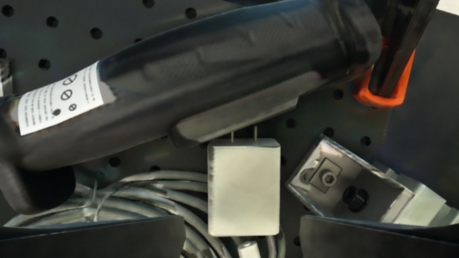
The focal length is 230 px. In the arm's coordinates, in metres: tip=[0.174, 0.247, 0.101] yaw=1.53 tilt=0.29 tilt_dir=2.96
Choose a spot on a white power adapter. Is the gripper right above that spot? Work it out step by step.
White power adapter: pixel (247, 194)
Going straight down, the gripper lands at: (242, 201)
Gap right in the picture ≈ 0.003 m
Gap up in the picture ≈ 0.003 m
Picture right, in the arm's axes = (cos(yaw), sin(yaw)) = (cos(1.53), sin(1.53)) = (0.041, 0.999)
Picture up, in the arm's axes = (-sin(yaw), cos(yaw)) = (-0.999, 0.041)
Move = gap right × picture right + gap up × picture up = 0.003 × (0.041, 0.999) + 0.003 × (-0.999, 0.041) = (-0.003, 0.003) m
Goal = tip + move = (0.174, 0.247) + (-0.003, 0.003) = (0.171, 0.250) m
Distance to move = √((-0.003)² + 0.003²) = 0.004 m
Lined up (within 0.02 m)? 0.004 < 0.02, so yes
